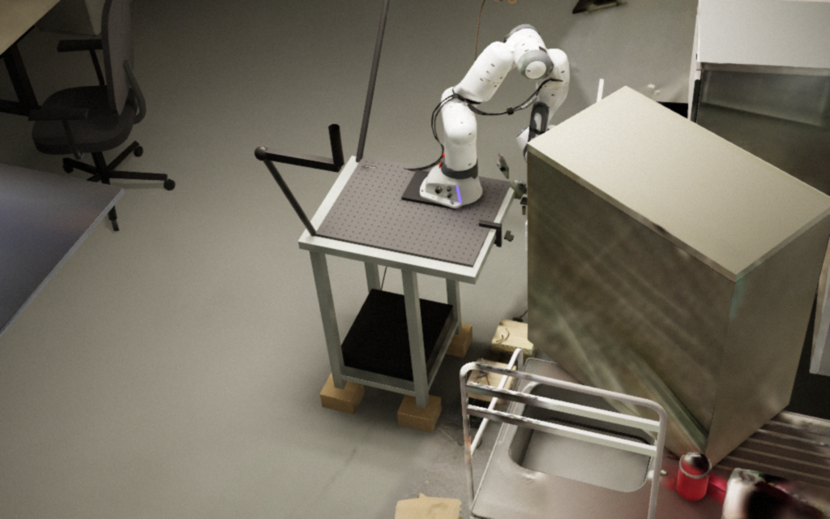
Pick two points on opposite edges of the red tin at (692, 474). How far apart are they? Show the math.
True size: about 13.3 cm
Opposite edges: (687, 499), (698, 452)
Size in pixels = sqrt((698 - 687)^2 + (499 - 452)^2) = 48 px
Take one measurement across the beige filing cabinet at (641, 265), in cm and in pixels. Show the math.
True size: about 84.8 cm
Opposite edges: (526, 203), (801, 353)
Size in pixels = sqrt((801 - 526)^2 + (353 - 203)^2) = 313 px
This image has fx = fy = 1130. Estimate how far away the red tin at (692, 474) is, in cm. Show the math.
Distance from the camera = focal length * true size / size in pixels = 1130 * 13.3 / 48 = 313.1 cm
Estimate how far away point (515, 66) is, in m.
3.677
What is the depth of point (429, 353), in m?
4.369
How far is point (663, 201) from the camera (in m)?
2.796
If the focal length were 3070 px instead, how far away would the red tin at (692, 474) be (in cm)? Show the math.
Distance from the camera = focal length * true size / size in pixels = 3070 * 13.3 / 48 = 850.6 cm
